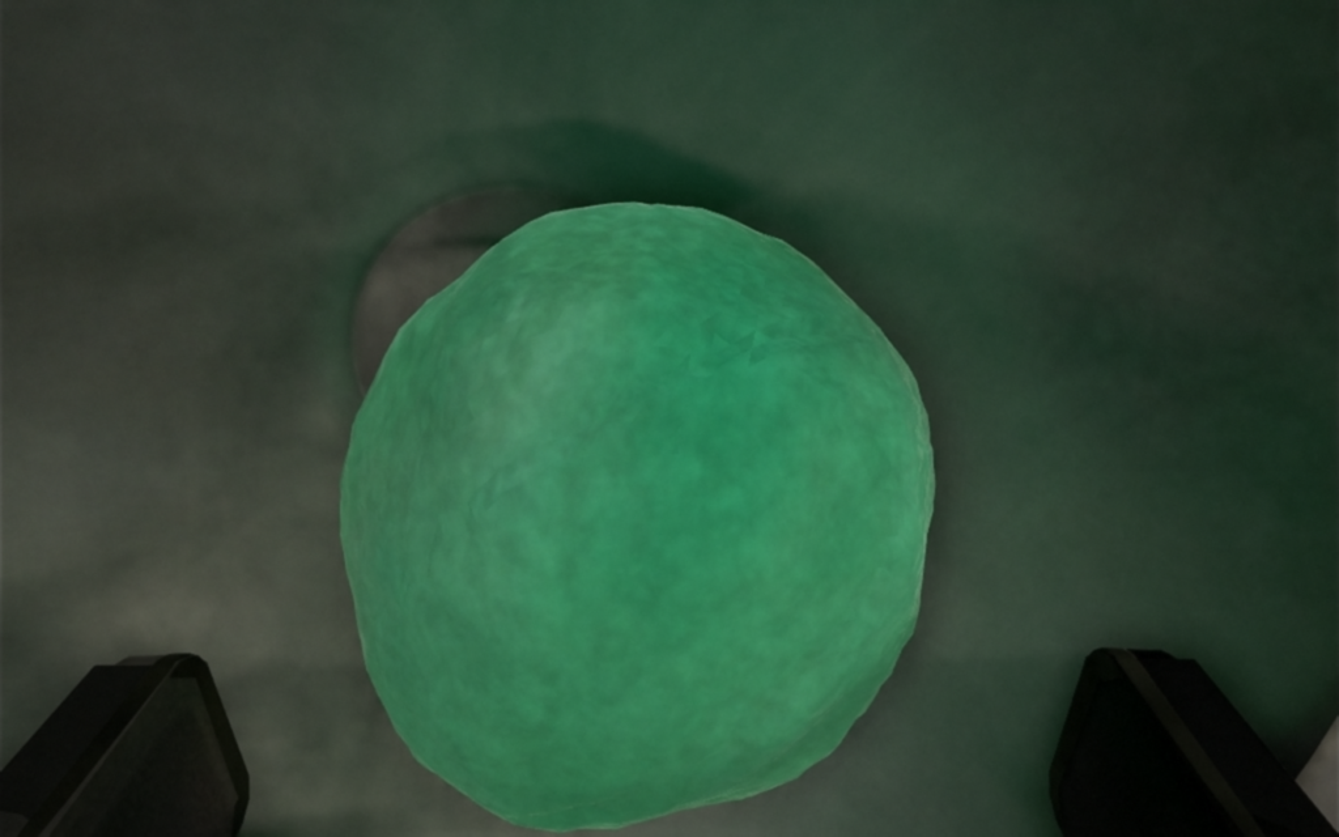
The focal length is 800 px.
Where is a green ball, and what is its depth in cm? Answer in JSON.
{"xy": [638, 553], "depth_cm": 6.2}
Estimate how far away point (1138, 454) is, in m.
0.081
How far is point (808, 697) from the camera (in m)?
0.069
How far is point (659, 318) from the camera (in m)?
0.065
